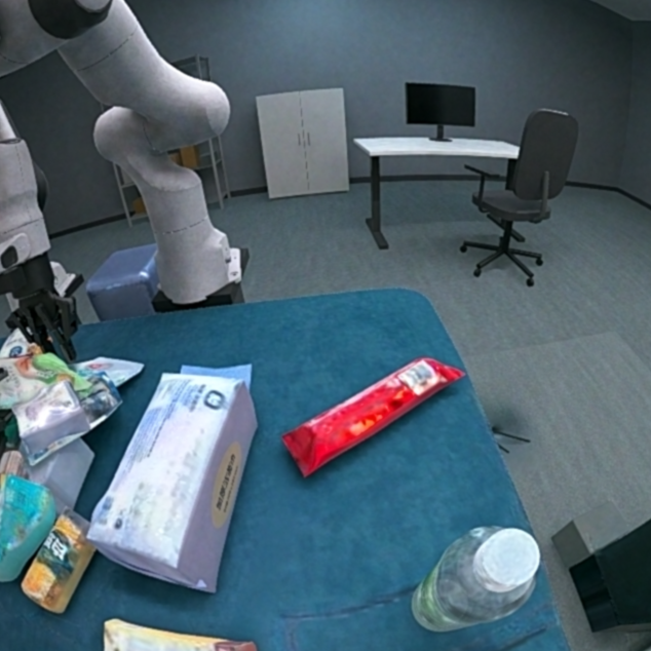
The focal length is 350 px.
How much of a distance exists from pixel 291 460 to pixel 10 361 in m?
0.423

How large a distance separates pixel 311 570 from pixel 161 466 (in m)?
0.167

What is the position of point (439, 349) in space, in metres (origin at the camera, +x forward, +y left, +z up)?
(0.499, -0.170, -0.036)

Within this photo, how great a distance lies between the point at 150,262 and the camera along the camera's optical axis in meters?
0.781

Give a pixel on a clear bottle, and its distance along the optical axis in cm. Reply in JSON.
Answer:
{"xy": [462, 592], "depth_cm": 13.1}

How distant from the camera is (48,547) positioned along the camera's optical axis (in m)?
0.222

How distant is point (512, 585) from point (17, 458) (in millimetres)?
478

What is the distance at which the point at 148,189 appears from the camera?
505 mm

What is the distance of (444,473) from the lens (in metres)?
0.341

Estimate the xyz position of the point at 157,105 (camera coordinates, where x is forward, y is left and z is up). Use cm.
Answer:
(39.3, 24.3, 31.7)

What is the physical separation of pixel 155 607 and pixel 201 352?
0.382 metres

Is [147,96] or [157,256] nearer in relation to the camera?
[147,96]

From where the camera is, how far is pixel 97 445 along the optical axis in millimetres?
390

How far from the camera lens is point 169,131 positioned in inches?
17.58

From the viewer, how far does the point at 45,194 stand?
1.359 ft

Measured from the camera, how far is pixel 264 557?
283mm

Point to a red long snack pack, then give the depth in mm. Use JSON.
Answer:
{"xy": [314, 448], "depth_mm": 340}

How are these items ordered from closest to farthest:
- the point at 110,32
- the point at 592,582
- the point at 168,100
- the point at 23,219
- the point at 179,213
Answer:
the point at 110,32
the point at 23,219
the point at 168,100
the point at 179,213
the point at 592,582

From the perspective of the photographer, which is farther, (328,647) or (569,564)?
(569,564)
